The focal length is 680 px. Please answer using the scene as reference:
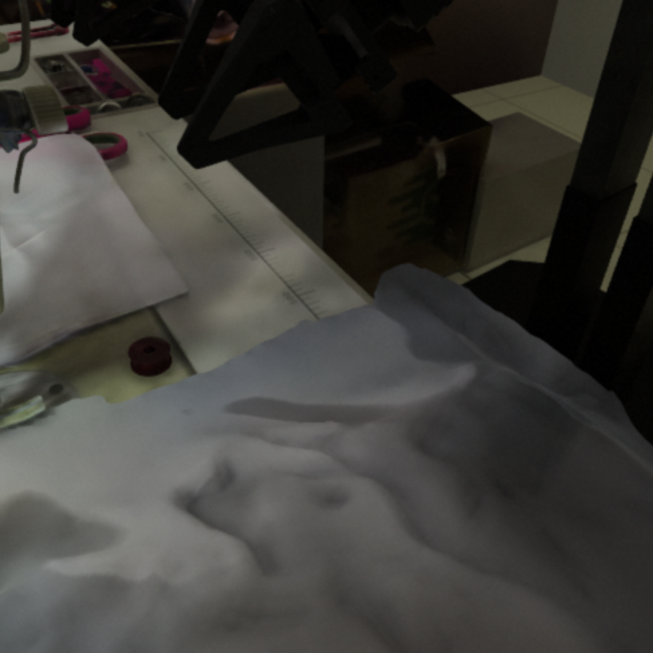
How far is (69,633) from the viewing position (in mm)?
210

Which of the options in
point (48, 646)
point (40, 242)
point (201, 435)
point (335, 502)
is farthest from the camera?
point (40, 242)

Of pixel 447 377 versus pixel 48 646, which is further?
pixel 447 377

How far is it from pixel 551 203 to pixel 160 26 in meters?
1.133

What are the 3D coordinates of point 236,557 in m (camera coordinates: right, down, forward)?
(-0.030, 0.077, 0.227)

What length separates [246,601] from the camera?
0.218m

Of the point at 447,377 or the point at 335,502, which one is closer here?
the point at 335,502

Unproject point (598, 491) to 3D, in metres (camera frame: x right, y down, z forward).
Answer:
(0.101, 0.061, 0.256)

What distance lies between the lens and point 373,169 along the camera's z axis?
1.408 m

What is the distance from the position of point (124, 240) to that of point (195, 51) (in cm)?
12.7

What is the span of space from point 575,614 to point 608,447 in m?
0.079

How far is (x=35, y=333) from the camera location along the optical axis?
1.131 feet

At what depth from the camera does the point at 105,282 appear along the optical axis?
1.278ft

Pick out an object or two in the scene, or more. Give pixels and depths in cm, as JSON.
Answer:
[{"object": "dark red bobbin", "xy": [154, 351], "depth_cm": 33.7}]

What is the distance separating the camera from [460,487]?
0.255 metres

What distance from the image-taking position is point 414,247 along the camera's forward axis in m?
1.601

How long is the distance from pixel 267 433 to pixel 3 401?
129 millimetres

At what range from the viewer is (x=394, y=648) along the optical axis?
209 millimetres
